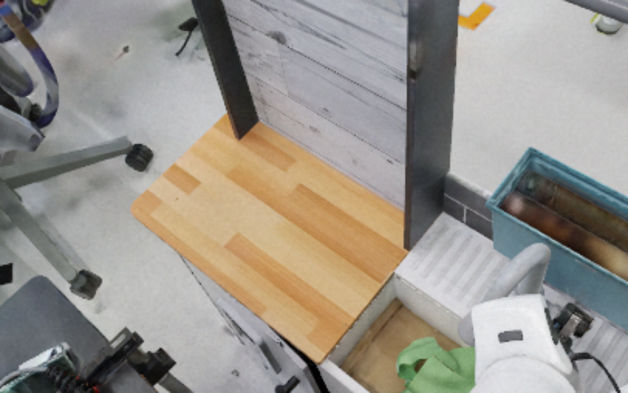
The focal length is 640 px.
I need to know if the teal planter box located at [590, 254] is closer than 100 cm to the camera.

yes

I'd like to know which is nearer the camera: the surface at [624, 59] or the grey cabinet door located at [262, 348].

the grey cabinet door located at [262, 348]

Need the farther of the surface at [387, 88] and the surface at [197, 342] from the camera.

the surface at [197, 342]

Which of the surface at [517, 266] and the surface at [10, 167] is the camera farther from?

the surface at [10, 167]

Is the surface at [354, 222] nearer the camera than the surface at [494, 17], or is it the reverse?

the surface at [354, 222]

